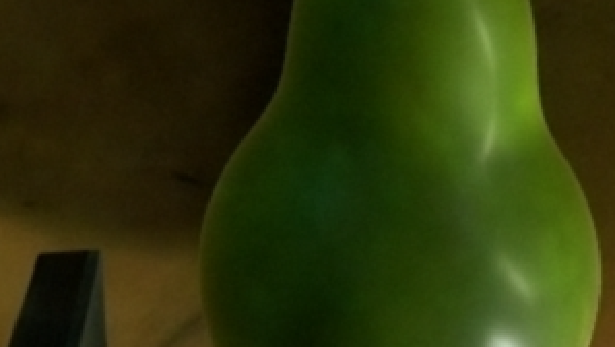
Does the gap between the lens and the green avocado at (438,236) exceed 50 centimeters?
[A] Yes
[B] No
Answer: [B]
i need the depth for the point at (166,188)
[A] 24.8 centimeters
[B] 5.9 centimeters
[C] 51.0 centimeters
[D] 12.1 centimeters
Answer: [A]
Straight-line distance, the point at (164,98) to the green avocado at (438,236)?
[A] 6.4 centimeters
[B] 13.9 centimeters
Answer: [A]
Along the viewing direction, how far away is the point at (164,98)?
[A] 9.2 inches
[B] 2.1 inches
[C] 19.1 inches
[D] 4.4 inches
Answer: [A]
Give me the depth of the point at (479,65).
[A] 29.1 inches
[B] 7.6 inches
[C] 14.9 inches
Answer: [B]
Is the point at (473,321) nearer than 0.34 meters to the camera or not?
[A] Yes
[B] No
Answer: [A]
